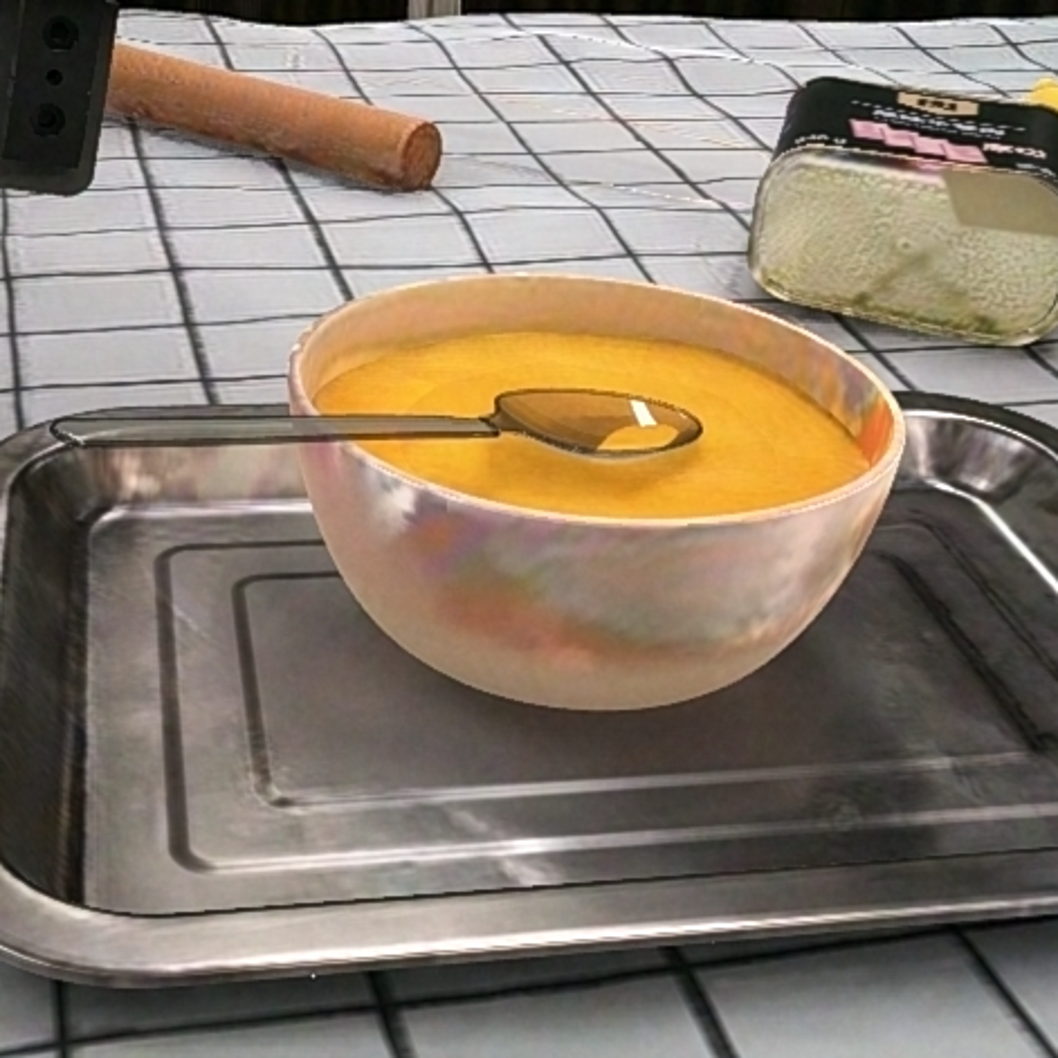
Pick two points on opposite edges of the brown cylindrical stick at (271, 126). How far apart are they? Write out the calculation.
Actual size: about 2.5 cm
Opposite edges: (265, 152), (282, 83)
Apparent size = sqrt((282 - 265)^2 + (152 - 83)^2) = 71 px
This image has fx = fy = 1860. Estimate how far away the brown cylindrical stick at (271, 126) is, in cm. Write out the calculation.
Depth = focal length * actual size / apparent size = 1860 * 2.5 / 71 = 65.5 cm
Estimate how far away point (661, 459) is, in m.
0.36
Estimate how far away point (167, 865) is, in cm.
30.4
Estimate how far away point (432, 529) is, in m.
0.31
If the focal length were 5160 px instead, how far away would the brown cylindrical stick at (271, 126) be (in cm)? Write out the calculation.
Depth = focal length * actual size / apparent size = 5160 * 2.5 / 71 = 181.7 cm
